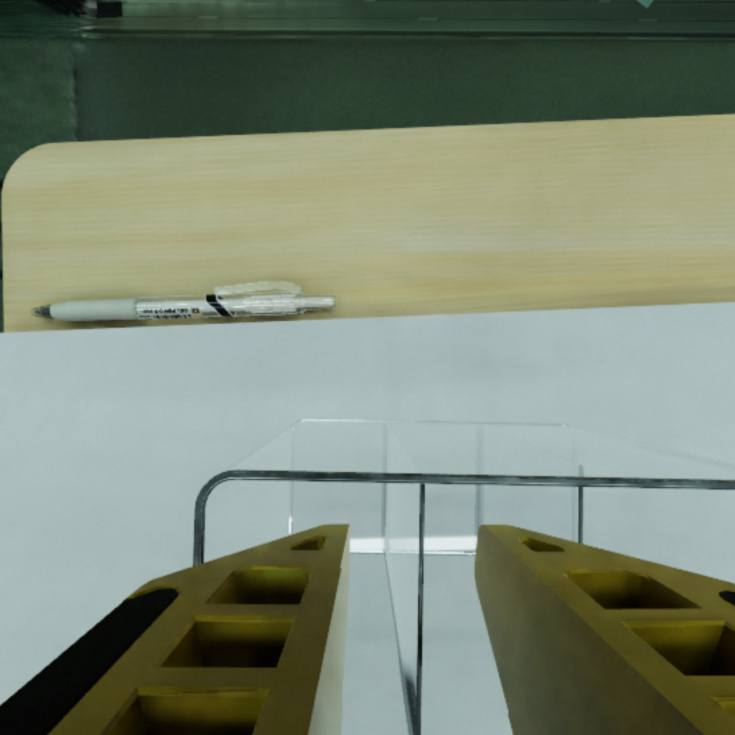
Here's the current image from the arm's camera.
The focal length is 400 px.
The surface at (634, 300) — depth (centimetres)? The camera is 20.3 cm from the surface at (634, 300).
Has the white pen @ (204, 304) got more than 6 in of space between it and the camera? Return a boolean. true
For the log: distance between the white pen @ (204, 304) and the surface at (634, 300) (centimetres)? The distance is about 21.0 cm.
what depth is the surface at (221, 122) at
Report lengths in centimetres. Estimated at 83.3 cm.
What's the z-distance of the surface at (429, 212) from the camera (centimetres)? That's 20.0 cm.
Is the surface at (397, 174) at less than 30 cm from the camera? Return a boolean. true
